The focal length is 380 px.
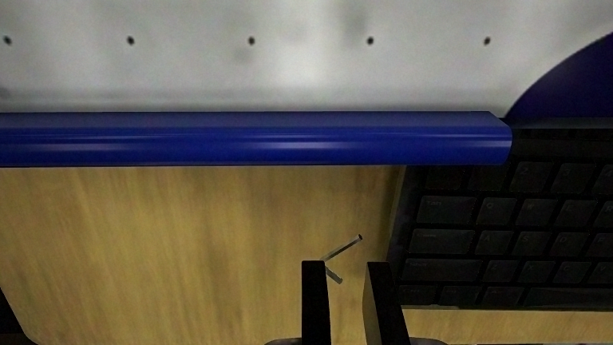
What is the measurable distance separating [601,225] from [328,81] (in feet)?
0.564

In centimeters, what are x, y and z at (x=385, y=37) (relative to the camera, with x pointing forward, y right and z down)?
(8.1, 1.7, -2.9)

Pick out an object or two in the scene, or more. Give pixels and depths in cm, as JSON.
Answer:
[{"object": "hex key", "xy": [356, 240], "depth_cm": 12.1}]

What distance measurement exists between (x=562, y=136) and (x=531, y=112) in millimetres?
83

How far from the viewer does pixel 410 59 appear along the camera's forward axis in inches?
3.27

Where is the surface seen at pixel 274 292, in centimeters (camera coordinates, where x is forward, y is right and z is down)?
(23.8, -2.0, 7.6)

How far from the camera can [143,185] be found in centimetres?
19.8

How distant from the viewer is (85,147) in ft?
0.255

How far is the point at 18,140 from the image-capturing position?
7.7 centimetres

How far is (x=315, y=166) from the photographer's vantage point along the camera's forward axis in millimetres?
195

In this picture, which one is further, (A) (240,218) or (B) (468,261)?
(A) (240,218)

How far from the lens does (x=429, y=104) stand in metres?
0.088

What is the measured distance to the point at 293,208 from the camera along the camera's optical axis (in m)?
0.208

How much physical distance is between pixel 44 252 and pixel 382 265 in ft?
0.670

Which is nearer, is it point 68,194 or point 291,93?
point 291,93

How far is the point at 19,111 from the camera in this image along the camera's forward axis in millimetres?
86

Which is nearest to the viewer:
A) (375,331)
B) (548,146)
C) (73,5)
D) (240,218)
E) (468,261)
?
(73,5)

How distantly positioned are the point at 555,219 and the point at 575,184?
0.020m
